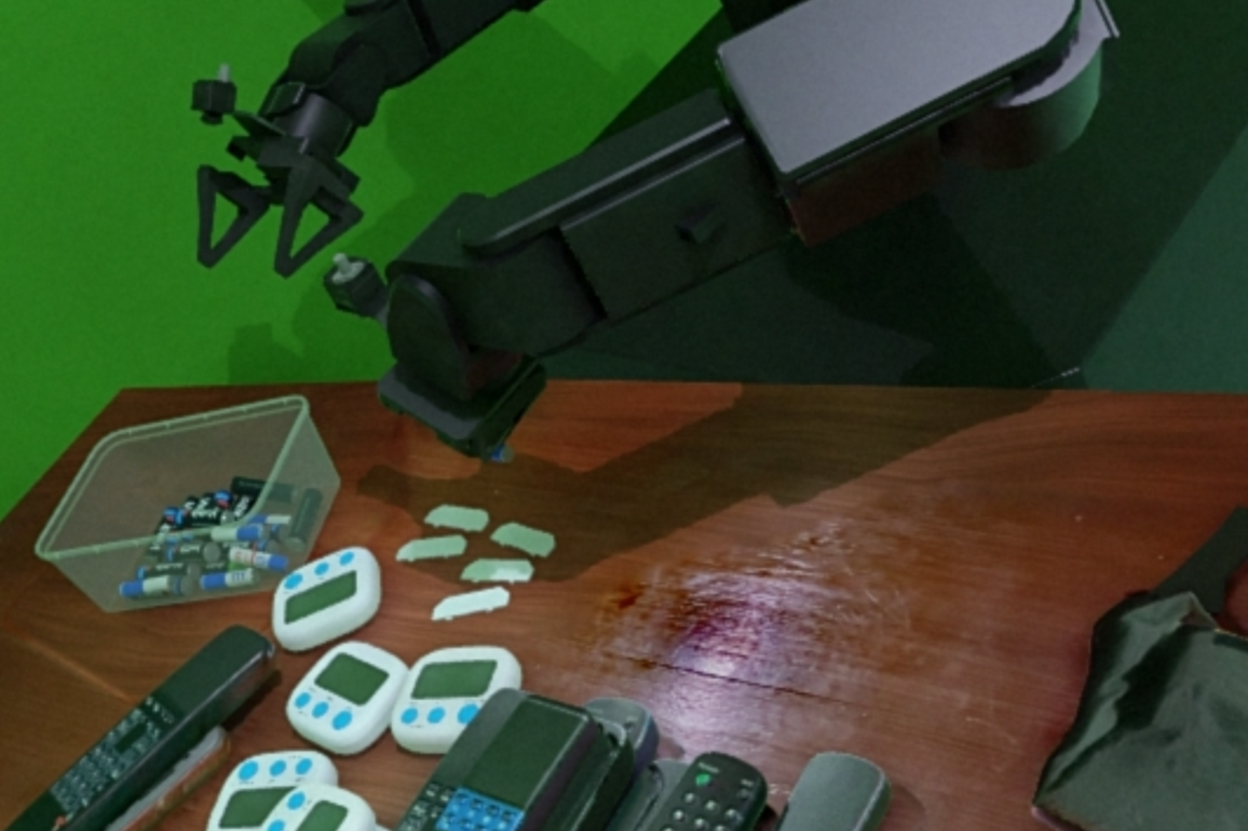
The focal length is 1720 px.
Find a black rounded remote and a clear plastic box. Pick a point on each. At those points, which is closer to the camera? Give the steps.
Black rounded remote: at (711, 829), depth ≈ 81.0 cm
Clear plastic box: at (106, 524), depth ≈ 127.0 cm
Depths: 81.0 < 127.0
Closer: black rounded remote
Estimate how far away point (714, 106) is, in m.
0.850
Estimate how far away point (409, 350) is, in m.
0.949
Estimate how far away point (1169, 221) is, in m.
1.182
